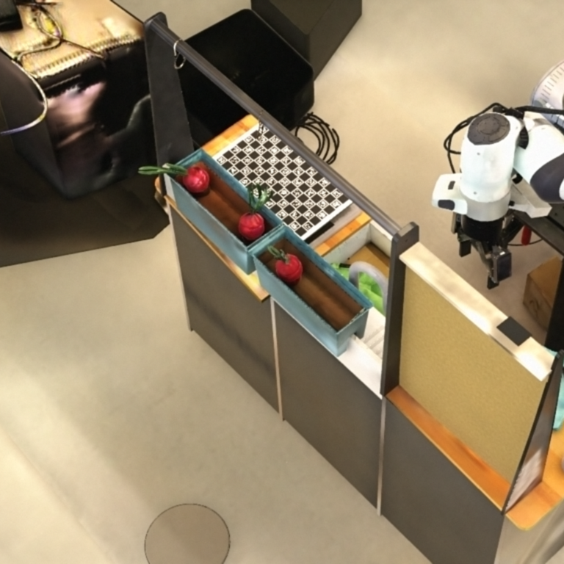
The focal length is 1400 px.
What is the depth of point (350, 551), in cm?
317.6
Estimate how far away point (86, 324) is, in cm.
351.9
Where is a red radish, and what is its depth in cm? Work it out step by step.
Pixel: (254, 228)
Endpoints: (247, 238), (260, 188)
Span in the image = √((260 − 247)² + (238 − 188)²) = 52 px
True span ≈ 10.6 cm
Distance = focal length × true span ÷ span in the image = 1400 × 10.6 ÷ 52 = 285.4 cm
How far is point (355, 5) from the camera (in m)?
4.022
